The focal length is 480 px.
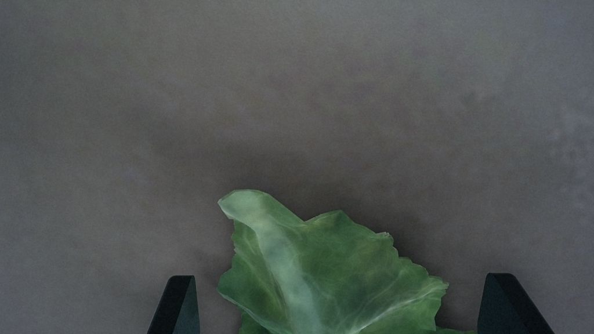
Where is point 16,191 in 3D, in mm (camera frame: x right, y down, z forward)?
(-80, 7, 137)

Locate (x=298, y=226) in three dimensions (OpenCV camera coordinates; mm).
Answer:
(0, 13, 107)

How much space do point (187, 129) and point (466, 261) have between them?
9.2 centimetres

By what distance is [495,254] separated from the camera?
0.478 ft

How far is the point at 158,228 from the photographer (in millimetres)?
142

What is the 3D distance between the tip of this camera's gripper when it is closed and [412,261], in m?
0.026

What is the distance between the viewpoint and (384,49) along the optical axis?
12.1cm

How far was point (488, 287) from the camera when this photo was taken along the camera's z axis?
12.4cm

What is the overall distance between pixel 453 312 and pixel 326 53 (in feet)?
0.306

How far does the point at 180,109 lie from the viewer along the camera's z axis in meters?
0.127

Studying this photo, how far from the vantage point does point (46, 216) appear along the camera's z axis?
14.0cm

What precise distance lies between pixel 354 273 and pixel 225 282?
0.044 meters

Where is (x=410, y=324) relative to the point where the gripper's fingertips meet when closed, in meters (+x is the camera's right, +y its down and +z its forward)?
(0.023, 0.015, 0.008)

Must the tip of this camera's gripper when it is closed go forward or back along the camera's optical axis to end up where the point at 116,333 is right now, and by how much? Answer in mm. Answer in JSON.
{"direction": "forward", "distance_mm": 21}

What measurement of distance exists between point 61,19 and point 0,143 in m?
0.040

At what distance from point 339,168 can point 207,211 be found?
0.040m

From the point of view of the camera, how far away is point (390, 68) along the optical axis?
0.123 meters

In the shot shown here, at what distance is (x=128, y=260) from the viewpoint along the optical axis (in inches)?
5.77

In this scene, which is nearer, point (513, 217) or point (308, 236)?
point (308, 236)

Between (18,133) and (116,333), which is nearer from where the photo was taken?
(18,133)

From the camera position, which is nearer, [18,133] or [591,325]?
[18,133]

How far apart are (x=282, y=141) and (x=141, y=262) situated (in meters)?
0.059

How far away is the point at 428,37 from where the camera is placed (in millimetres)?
119

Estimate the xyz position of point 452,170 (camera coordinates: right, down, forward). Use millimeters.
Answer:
(43, 1, 134)

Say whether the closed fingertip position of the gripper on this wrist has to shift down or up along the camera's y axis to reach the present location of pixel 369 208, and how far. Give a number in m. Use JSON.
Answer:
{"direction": "up", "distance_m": 0.021}
